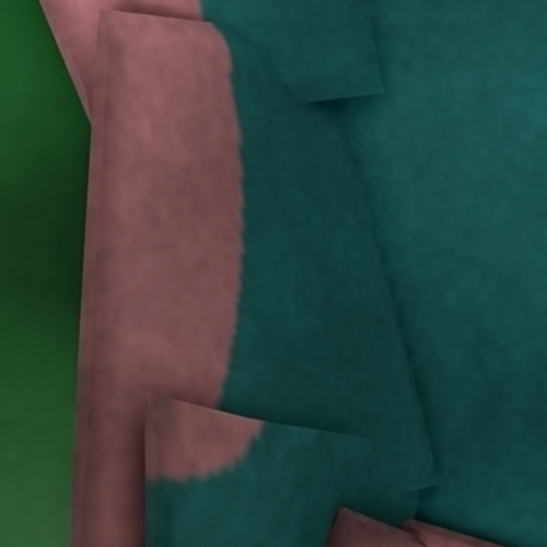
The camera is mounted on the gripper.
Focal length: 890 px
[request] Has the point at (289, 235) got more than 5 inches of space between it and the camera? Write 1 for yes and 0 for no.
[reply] 1
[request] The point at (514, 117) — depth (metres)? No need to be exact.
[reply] 0.17 metres
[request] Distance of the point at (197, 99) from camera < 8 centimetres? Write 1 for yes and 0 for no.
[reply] 0
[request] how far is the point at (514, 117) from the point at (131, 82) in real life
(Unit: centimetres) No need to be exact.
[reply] 7 centimetres
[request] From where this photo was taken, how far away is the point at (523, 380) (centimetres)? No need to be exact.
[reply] 17 centimetres
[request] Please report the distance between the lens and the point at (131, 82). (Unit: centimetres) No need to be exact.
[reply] 15 centimetres
